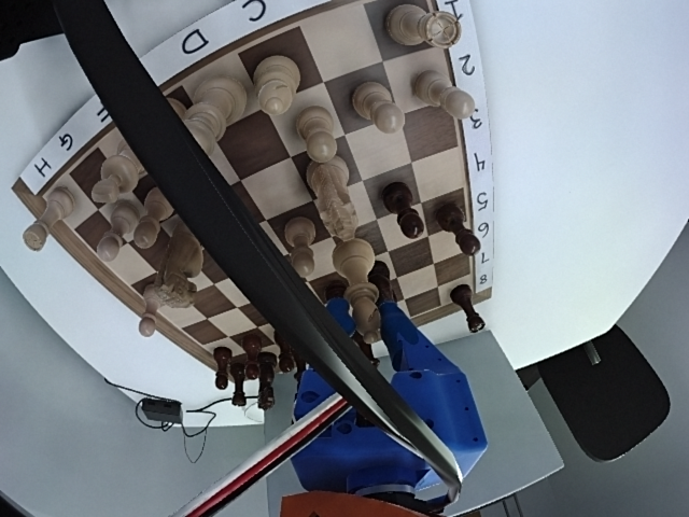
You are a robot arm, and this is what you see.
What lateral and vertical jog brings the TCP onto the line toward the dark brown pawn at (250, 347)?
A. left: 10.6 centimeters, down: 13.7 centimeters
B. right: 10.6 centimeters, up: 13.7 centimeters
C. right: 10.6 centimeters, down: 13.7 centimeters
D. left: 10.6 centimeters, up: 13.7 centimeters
A. left: 10.6 centimeters, down: 13.7 centimeters
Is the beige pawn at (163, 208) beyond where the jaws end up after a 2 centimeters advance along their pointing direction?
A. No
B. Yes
B. Yes
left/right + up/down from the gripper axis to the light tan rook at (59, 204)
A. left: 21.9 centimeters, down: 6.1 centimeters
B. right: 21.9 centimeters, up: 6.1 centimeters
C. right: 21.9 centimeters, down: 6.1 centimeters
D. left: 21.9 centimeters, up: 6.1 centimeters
D. left: 21.9 centimeters, up: 6.1 centimeters
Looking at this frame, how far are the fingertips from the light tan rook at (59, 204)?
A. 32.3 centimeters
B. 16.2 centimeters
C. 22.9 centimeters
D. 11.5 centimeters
C. 22.9 centimeters
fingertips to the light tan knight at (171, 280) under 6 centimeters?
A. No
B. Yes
A. No
